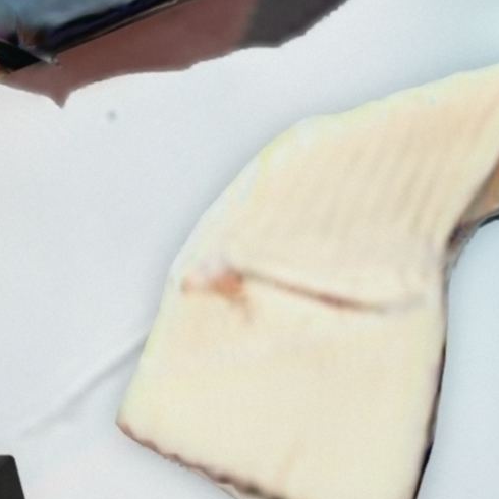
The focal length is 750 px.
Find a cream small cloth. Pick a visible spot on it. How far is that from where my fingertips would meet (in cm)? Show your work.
Where the fingertips would meet: at (336, 479), depth ≈ 10.5 cm
Cream small cloth: at (330, 378), depth ≈ 14.2 cm
Forward = object depth - fingertip depth = 14.2 - 10.5 = 3.7 cm
Right of the fingertips ≈ 0.0 cm
Down from the fingertips ≈ -0.4 cm
Distance = sqrt(forward^2 + right^2 + down^2) = sqrt(3.7^2 + 0.0^2 + (-0.4)^2) = 3.7 cm
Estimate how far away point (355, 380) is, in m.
0.14
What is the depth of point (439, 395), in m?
0.15
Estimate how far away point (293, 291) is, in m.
0.15
